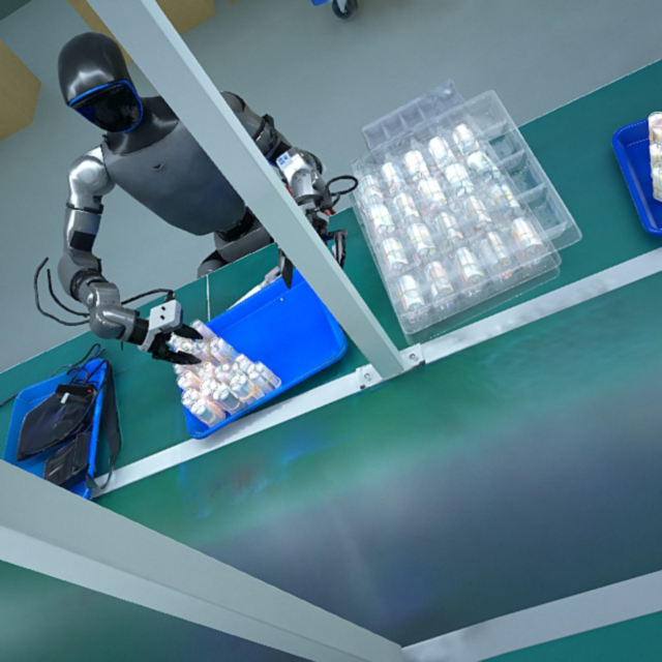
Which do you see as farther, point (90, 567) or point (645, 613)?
point (645, 613)

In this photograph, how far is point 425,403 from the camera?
3.416 feet

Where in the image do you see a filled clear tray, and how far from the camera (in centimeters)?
(416, 322), 106.7 centimeters

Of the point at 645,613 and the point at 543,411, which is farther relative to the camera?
the point at 543,411

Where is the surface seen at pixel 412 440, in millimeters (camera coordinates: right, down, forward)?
(127, 170, 1018)

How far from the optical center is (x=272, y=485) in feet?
3.560

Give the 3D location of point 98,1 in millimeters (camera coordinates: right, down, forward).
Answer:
(-201, -286, 566)

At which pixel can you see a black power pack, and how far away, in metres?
(76, 459), 1.247 metres

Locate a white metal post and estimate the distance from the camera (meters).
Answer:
[136,18], 0.582 meters

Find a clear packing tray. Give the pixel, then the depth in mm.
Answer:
(494, 240), 1032 mm

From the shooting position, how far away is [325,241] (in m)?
1.097

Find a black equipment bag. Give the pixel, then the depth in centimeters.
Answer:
(50,425), 134.7 centimeters

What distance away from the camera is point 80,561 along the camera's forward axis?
16.06 inches

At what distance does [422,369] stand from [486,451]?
0.601 feet

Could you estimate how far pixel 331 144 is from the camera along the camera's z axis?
2.757 meters

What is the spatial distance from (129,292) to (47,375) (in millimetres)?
1354

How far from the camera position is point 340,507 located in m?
1.010

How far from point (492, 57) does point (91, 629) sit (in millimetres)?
2427

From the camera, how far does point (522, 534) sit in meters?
0.872

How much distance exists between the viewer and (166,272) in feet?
9.137

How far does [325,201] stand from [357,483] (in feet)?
1.511

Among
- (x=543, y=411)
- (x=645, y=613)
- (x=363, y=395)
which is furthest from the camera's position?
(x=363, y=395)
